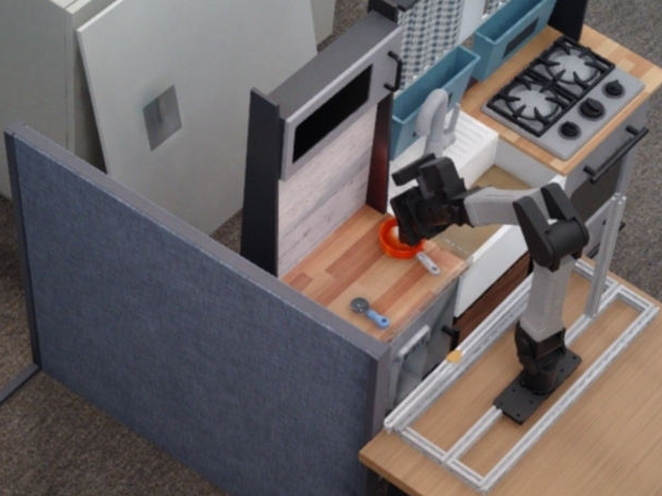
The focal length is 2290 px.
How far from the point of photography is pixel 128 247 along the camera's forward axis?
423.8cm

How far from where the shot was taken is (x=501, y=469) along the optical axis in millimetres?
4104

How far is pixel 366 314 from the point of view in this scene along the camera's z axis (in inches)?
169.60

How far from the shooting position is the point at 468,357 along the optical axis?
4.27m

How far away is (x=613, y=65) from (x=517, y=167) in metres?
0.32

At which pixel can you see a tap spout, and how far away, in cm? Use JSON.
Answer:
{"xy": [429, 111], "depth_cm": 439.0}

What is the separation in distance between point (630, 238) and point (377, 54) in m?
1.33

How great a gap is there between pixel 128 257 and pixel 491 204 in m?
0.70

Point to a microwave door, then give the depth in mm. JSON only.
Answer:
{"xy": [358, 90], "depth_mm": 4117}

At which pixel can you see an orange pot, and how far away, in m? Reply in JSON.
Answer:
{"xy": [413, 252], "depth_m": 4.399}

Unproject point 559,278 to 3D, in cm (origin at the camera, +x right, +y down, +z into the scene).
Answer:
(40.0, 5.4, 400.2)

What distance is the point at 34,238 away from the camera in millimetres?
4460

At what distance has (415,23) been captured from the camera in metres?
4.31

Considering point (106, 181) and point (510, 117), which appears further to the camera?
point (510, 117)

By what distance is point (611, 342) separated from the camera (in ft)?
14.22

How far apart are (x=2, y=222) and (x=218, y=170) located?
1.645ft

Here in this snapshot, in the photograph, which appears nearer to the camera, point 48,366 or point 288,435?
point 288,435

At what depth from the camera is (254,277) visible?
403.7 cm

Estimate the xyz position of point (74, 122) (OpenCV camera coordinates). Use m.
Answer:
(-0.536, -0.261, 4.770)
